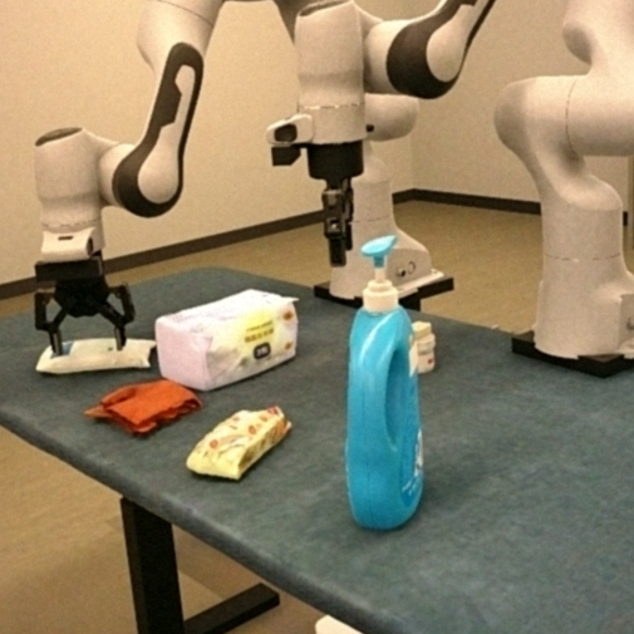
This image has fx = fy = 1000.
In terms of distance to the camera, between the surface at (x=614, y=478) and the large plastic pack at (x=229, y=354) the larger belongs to the large plastic pack at (x=229, y=354).
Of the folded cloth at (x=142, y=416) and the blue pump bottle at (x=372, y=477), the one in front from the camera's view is the blue pump bottle.
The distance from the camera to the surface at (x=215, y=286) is 7 feet.
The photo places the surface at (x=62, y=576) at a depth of 8 feet.
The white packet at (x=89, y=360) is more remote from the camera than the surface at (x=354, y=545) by 2 feet.
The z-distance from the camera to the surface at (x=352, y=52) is 4 feet.
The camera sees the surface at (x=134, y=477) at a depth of 4 feet.
